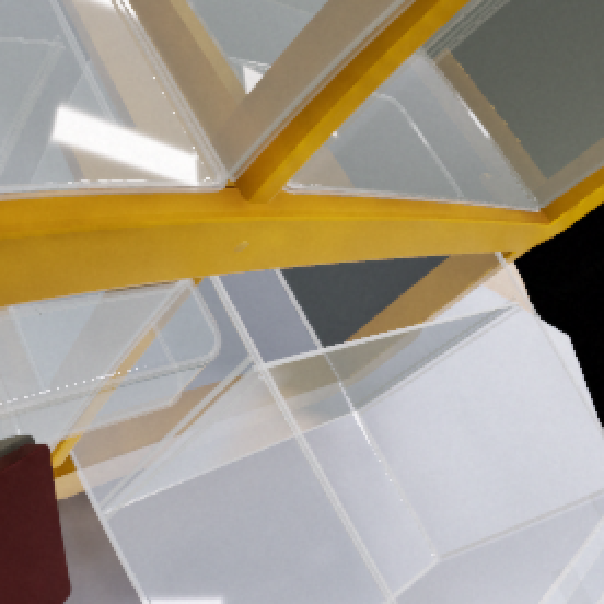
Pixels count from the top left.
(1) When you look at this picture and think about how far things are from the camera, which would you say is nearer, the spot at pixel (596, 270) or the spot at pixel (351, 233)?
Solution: The spot at pixel (351, 233)
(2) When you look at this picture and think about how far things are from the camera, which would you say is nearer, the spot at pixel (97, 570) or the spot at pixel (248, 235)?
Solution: The spot at pixel (248, 235)
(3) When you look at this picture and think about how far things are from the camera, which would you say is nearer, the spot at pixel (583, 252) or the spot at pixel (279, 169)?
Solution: The spot at pixel (279, 169)
